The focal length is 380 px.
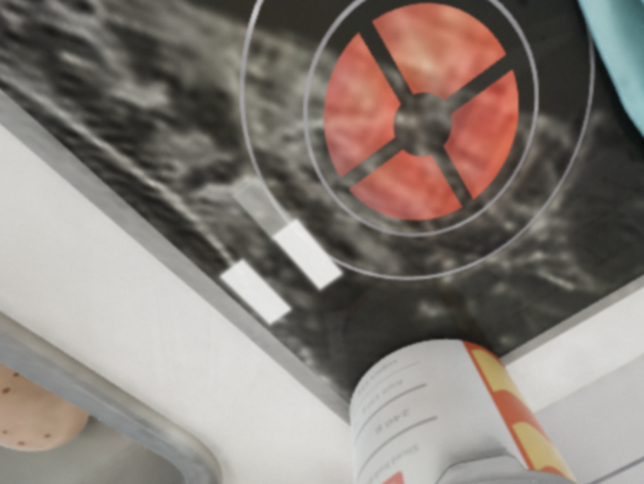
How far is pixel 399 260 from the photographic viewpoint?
117mm

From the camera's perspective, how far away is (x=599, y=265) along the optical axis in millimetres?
115

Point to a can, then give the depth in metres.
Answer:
(442, 448), 0.086 metres

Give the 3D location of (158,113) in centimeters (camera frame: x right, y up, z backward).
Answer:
(-3.7, 2.9, -10.5)

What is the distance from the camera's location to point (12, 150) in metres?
0.114

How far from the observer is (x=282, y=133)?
10.5 cm

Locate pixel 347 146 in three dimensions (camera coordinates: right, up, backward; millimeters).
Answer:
(8, 24, -106)

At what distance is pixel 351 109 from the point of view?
0.336 feet

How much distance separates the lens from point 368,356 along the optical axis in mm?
130

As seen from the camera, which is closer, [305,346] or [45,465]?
[305,346]

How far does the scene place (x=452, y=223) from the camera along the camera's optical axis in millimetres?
112

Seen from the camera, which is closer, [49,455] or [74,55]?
[74,55]

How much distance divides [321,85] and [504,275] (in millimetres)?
78

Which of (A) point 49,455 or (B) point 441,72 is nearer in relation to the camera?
(B) point 441,72

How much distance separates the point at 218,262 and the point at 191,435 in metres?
0.078

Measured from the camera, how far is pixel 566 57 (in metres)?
0.096

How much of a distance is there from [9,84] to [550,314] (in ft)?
0.528
